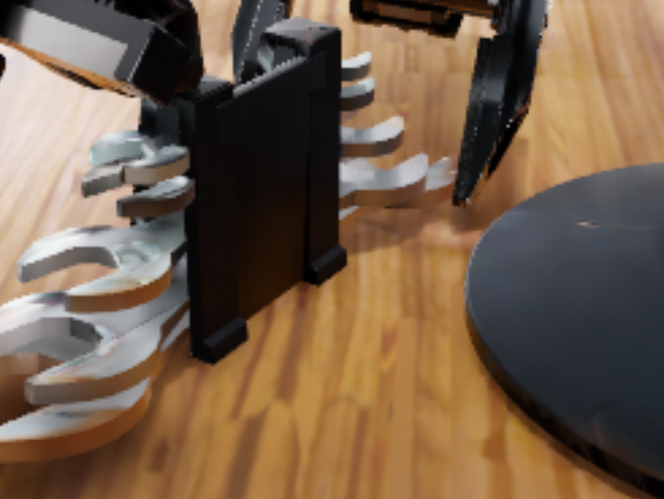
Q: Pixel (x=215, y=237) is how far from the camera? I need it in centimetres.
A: 37 cm
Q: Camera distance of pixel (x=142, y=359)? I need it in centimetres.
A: 34 cm
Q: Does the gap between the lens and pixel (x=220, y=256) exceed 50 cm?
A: no
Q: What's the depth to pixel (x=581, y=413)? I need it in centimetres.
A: 35 cm
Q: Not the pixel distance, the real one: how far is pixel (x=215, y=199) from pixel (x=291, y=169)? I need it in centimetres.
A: 4 cm
